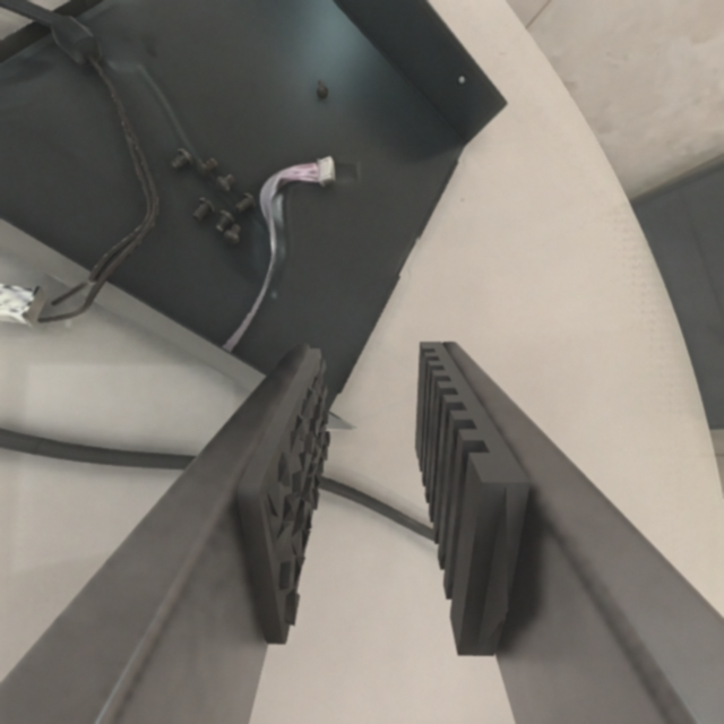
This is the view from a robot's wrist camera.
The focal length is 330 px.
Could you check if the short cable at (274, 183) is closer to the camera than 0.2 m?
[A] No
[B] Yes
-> [B]
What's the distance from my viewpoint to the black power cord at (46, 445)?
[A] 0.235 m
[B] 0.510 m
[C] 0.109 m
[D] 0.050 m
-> [C]
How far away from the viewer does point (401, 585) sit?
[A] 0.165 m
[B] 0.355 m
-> [A]
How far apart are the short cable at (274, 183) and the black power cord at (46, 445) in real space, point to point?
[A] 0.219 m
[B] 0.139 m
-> [B]
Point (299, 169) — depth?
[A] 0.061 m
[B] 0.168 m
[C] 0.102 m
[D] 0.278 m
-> [B]
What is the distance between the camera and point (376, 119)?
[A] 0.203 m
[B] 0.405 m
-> [A]
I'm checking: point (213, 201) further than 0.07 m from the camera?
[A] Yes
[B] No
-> [A]
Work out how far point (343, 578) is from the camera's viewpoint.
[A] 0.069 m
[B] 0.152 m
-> [B]
